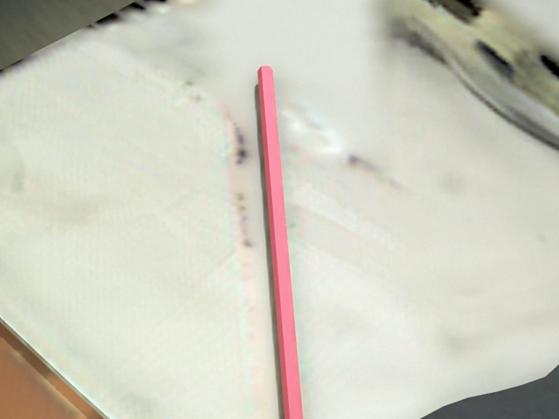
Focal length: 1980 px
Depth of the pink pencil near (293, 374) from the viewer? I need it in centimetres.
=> 50.2
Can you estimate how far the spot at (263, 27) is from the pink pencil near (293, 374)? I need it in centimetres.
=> 13.9
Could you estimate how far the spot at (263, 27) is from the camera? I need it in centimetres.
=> 60.1
